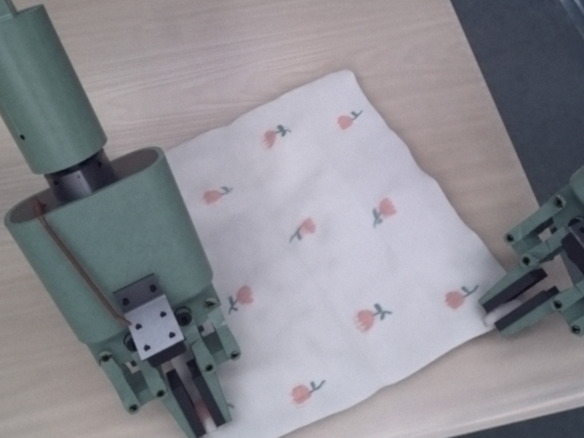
From where the picture was taken, pixel [98, 20] is about 25.6 inches away.
Of pixel [374, 57] and pixel [172, 297], the one sitting further away is pixel [374, 57].
Seen from the camera, pixel [301, 206] lies at a depth of 21.7 inches.
Pixel [212, 146] has a depth from the camera of 23.0 inches.
Along the camera's viewing axis, pixel [139, 100] is 24.0 inches out.
From the lens, pixel [291, 197] is about 22.0 inches away.
Between pixel [301, 206] and pixel [139, 100], the distance is 7.9 inches.
